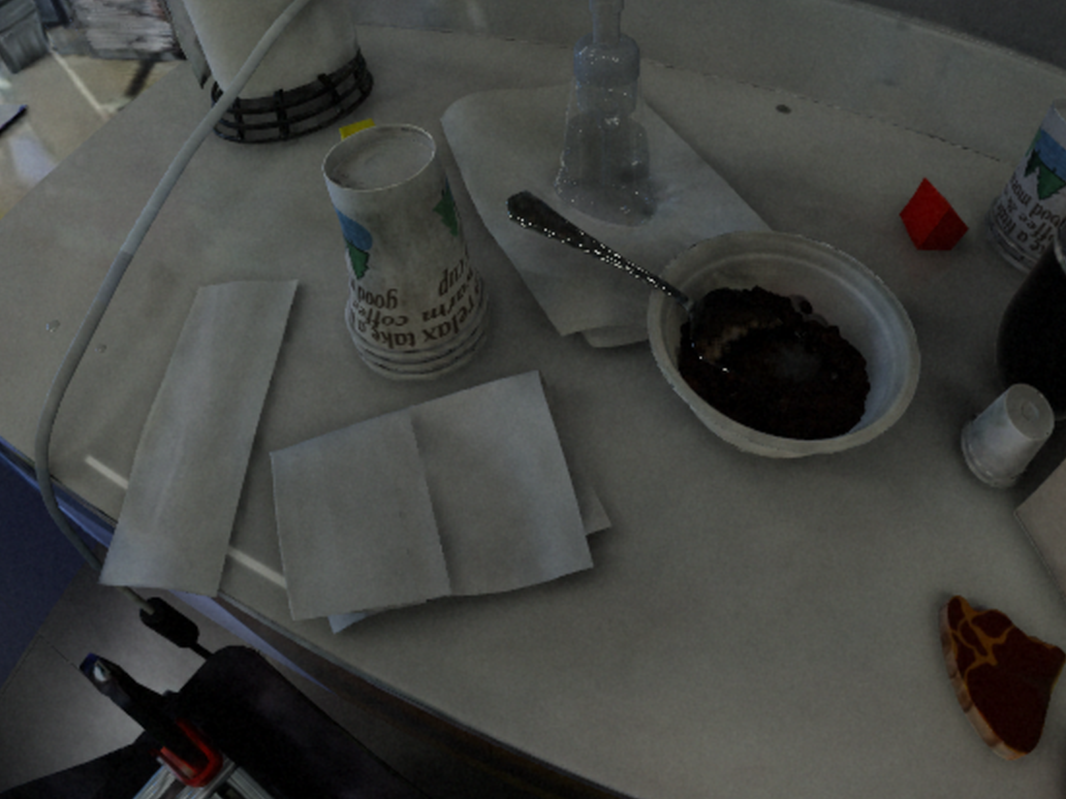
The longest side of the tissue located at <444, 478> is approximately 17 cm.
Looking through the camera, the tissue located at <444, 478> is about 38 cm away.
